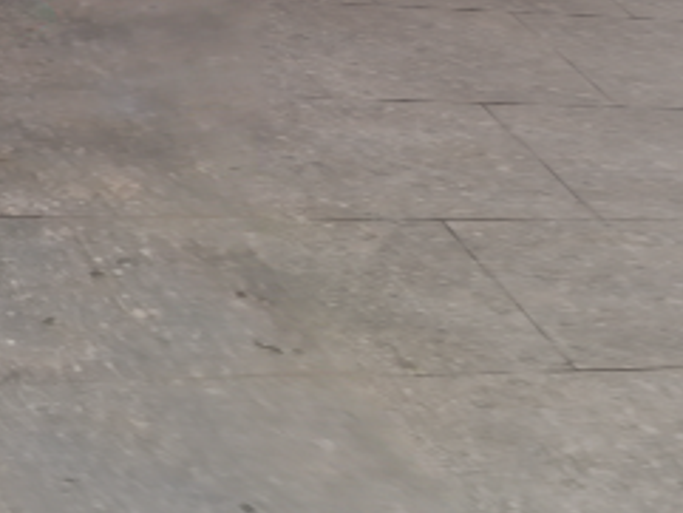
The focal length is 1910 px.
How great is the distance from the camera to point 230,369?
2484 millimetres

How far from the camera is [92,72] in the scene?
124.41 inches

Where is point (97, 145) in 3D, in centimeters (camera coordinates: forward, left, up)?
(293.3, 37.4, 17.1)

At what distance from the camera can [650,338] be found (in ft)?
9.399

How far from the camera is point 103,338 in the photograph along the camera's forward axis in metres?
2.464

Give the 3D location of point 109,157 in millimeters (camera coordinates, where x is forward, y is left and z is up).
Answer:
(2910, 353, 152)

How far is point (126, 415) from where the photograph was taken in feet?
7.643

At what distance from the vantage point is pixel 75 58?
10.470 feet

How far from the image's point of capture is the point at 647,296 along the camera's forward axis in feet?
9.779

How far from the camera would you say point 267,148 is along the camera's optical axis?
3.081 metres

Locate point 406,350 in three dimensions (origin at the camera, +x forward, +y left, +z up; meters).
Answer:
(2.649, -0.086, -0.127)

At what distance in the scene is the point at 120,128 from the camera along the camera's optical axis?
3.005 metres
